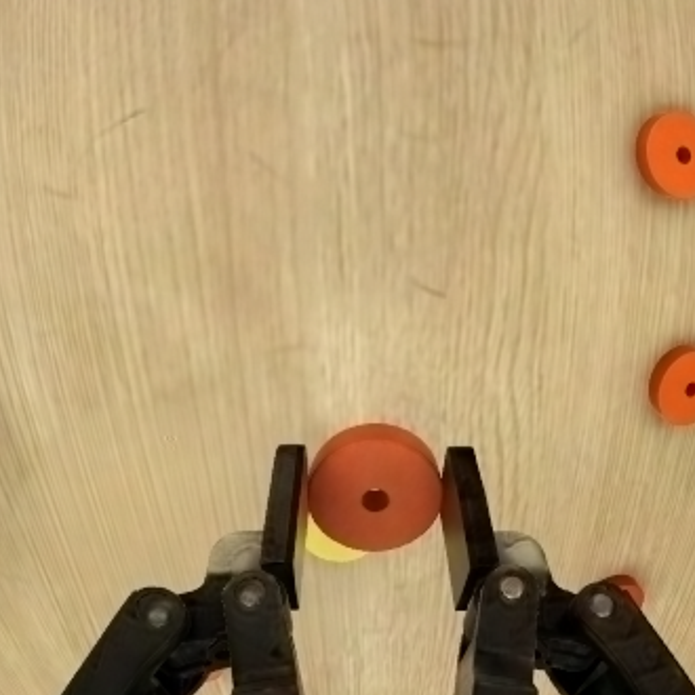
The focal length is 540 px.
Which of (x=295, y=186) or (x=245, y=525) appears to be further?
(x=245, y=525)

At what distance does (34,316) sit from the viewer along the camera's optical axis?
20.6 cm

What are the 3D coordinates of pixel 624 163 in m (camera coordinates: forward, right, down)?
(0.188, 0.109, -0.075)

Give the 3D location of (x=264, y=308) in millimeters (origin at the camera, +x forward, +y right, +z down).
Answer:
(206, -32, -15)

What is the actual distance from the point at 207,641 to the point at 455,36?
202 mm

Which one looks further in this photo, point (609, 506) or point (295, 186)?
point (609, 506)

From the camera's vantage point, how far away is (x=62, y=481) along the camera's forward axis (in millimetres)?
230

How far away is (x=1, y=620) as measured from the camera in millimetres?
264

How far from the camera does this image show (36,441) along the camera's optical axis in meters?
0.224

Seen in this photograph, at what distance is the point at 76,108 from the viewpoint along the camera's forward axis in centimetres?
18.1

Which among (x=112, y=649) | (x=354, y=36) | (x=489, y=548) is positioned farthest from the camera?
(x=354, y=36)

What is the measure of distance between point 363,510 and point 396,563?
123 millimetres

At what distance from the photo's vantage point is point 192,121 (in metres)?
0.184

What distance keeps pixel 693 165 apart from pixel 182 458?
24.7 centimetres

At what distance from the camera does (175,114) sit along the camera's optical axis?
0.601 feet

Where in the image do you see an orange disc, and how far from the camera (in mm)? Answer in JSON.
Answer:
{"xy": [371, 462], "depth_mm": 133}

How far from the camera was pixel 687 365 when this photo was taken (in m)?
0.202

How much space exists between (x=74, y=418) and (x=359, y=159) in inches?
6.42
